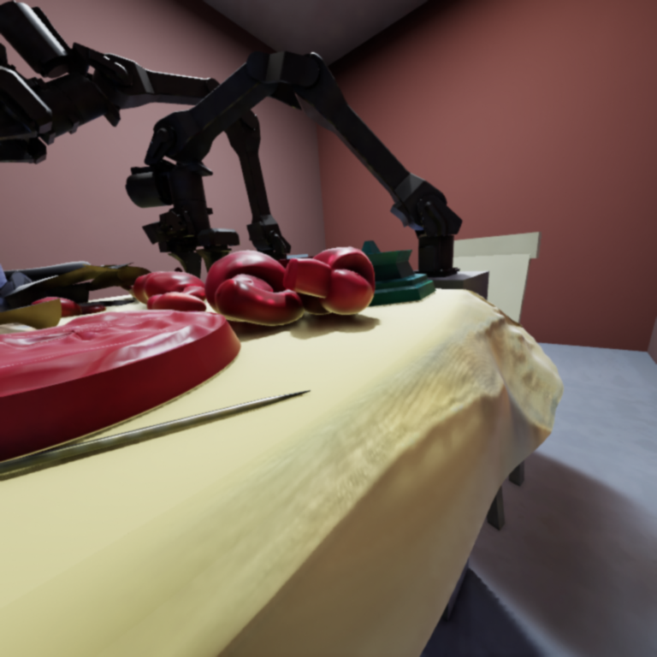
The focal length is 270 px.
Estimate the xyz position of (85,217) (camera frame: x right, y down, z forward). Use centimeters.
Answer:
(-135.9, -61.9, 151.1)

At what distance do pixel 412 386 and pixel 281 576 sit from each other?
7.4cm

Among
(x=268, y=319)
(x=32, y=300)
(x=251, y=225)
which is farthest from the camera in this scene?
(x=251, y=225)

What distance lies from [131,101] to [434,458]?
0.73 m

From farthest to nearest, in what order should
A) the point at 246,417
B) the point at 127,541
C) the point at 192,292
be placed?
the point at 192,292 → the point at 246,417 → the point at 127,541

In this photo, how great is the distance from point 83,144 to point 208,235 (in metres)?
1.75

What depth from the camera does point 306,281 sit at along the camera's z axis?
174 mm

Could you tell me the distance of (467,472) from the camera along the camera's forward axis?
10.7 centimetres

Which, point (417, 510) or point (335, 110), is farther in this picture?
point (335, 110)

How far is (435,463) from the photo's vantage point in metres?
0.10

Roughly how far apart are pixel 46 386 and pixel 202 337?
0.05 meters

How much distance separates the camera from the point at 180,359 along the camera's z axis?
103 mm

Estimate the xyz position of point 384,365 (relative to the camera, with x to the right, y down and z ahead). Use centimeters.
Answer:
(2.4, 1.6, 11.5)

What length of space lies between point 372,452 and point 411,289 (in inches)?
7.39

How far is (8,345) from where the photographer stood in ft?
0.34

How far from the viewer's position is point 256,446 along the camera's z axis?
0.07 m

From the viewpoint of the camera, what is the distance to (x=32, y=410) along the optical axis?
74mm

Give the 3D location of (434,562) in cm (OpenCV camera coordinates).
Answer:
(3.5, 7.8, 9.1)

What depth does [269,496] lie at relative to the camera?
0.201 feet

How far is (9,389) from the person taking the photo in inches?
2.95

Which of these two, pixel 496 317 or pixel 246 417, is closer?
pixel 246 417

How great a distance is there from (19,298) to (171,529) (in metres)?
0.47

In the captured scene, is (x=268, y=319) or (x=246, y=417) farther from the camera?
(x=268, y=319)
